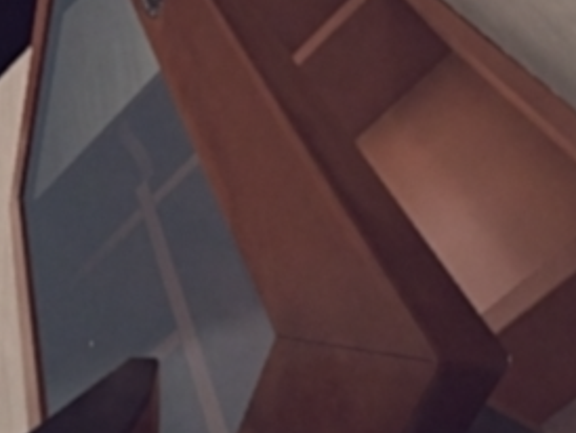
Which is the far one, the surface at x=146, y=364 or the surface at x=490, y=68? Format: JSON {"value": "surface at x=490, y=68"}
Tell me how far into the scene the surface at x=244, y=120 sits, measured from the camera. Report lengths in centimetres. A rough figure will do. Format: JSON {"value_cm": 11}
Give me the range from the camera to the surface at x=486, y=114. Report lengths in centimetres. A rough figure will do. Format: JSON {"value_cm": 28}
